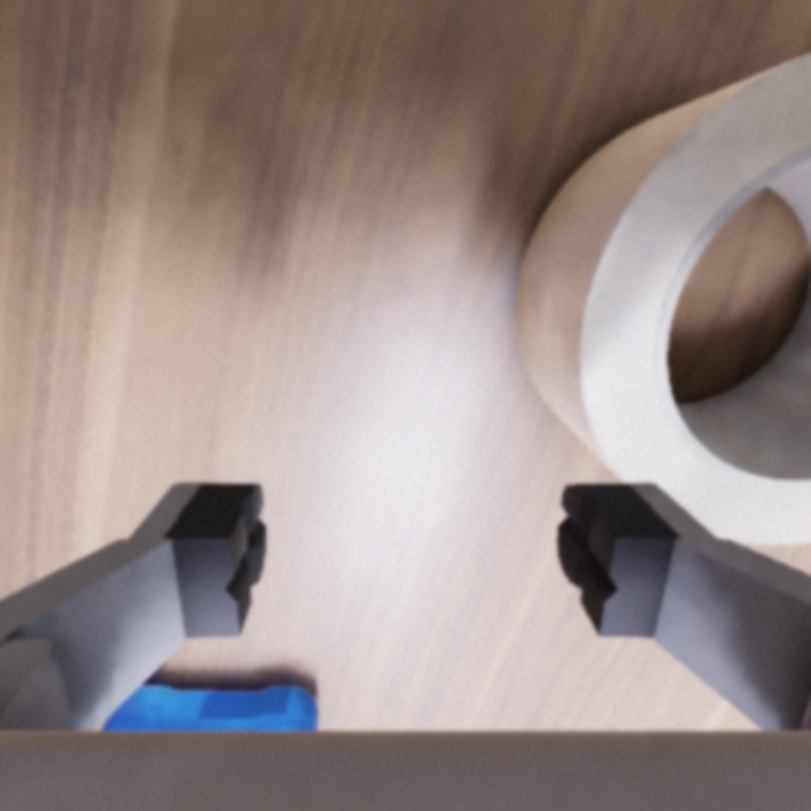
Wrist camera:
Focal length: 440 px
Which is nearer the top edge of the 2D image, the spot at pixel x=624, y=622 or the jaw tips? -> the jaw tips
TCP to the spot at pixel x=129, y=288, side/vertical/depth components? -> 89 millimeters to the left, then 33 millimeters up, then 75 millimeters forward
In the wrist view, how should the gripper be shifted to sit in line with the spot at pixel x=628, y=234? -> 47 millimeters to the right, then 50 millimeters up
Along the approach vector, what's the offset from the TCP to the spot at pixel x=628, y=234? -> 25 millimeters
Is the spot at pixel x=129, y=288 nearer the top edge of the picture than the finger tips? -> yes
